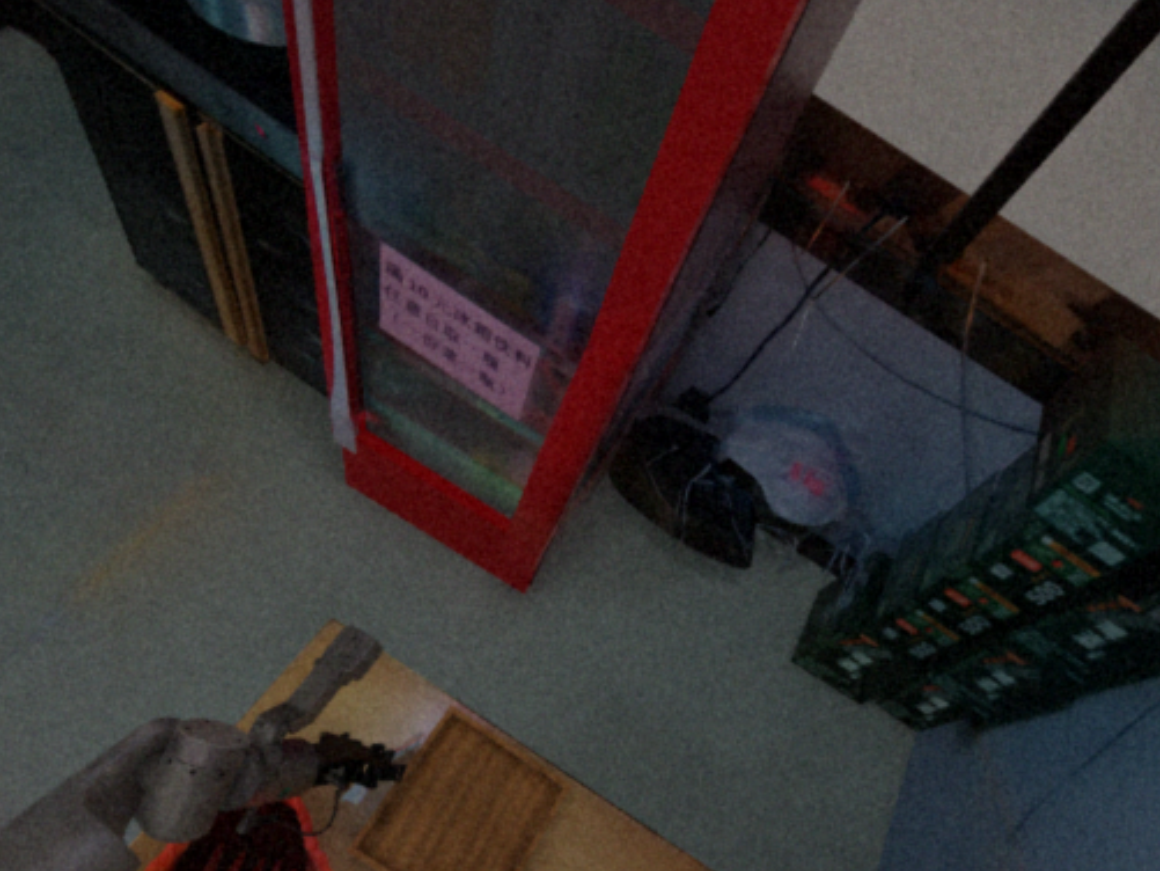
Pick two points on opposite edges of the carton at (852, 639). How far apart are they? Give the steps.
True span ≈ 33.7 cm
Edges: (833, 581), (873, 699)
Span in the image = √((873 − 833)² + (699 − 581)²) = 125 px
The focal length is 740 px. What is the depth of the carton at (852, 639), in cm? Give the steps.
Distance from the camera = focal length × true span / span in the image = 740 × 33.7 / 125 = 199.5 cm
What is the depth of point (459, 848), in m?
0.96
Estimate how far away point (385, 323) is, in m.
1.30
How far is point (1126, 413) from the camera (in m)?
1.20
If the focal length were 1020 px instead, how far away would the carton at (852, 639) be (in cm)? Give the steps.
Distance from the camera = focal length × true span / span in the image = 1020 × 33.7 / 125 = 275.0 cm
